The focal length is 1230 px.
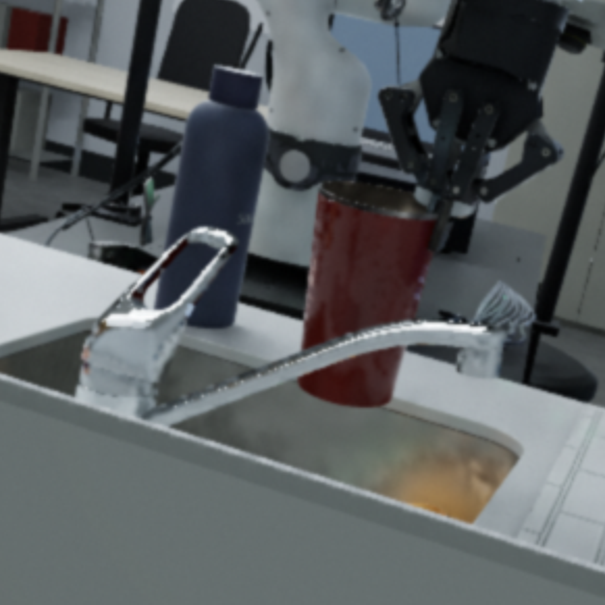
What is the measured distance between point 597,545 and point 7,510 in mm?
385

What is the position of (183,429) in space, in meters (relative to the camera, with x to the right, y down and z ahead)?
(-0.102, 0.110, 1.072)

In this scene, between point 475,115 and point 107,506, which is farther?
point 475,115

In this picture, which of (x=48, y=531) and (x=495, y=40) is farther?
(x=495, y=40)

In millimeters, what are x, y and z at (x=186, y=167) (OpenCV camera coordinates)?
(-97, -114, 1054)

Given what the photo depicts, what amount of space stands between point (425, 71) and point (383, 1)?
0.295m

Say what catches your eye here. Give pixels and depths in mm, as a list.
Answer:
- faucet [134, 342]: 675 mm
- silver tap spout [481, 346]: 606 mm

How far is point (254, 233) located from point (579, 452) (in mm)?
578

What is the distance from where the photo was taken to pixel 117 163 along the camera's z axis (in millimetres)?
1634

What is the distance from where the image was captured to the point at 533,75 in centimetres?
77.2

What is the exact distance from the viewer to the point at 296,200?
1384mm

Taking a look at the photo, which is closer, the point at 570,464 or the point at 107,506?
the point at 107,506

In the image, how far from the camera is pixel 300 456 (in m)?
1.036

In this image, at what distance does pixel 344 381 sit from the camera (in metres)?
0.840

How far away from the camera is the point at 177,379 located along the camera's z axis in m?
1.066

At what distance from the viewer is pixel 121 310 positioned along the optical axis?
69.0cm

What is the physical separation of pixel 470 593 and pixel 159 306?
66.8cm

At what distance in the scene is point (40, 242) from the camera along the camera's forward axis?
142.2 cm
